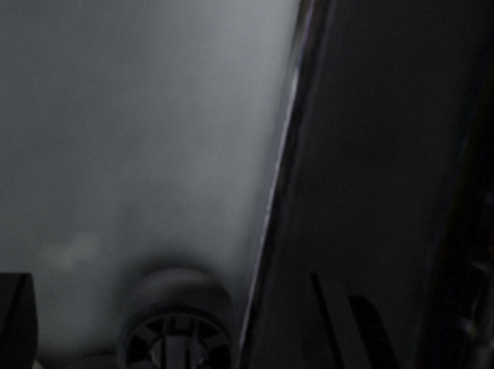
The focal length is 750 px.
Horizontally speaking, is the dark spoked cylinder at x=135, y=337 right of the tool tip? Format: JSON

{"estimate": false}

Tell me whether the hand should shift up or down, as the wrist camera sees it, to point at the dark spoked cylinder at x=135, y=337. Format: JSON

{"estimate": "down"}

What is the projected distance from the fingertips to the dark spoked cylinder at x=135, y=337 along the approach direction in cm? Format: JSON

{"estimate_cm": 4.0}

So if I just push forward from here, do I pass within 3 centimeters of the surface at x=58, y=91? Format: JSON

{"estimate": false}

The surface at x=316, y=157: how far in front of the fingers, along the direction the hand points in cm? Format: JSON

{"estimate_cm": 3.9}

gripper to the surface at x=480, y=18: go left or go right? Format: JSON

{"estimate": "right"}

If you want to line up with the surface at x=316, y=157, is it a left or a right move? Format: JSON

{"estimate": "right"}

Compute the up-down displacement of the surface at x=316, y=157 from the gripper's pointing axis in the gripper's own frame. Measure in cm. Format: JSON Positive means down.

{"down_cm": -1.9}

